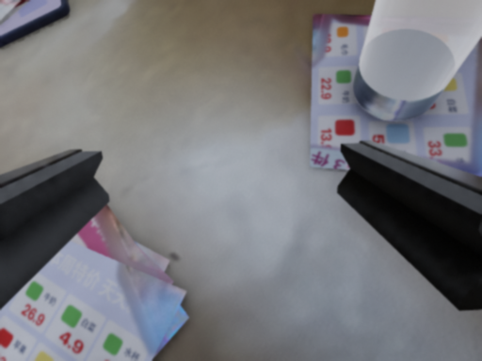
The lateral and vertical move bringing the gripper in line with the point at [175, 299] is 1.3 inches to the left and 4.1 inches down.
In gripper coordinates, the offset from the fingertips to the point at [120, 233] is 3.1 inches to the left, 2.9 inches down and 3.0 inches forward.
The separation between the fingertips and the point at [391, 104] measures 5.2 inches.
For the fingertips to be even with the point at [175, 299], the arm must advance 1.5 inches.
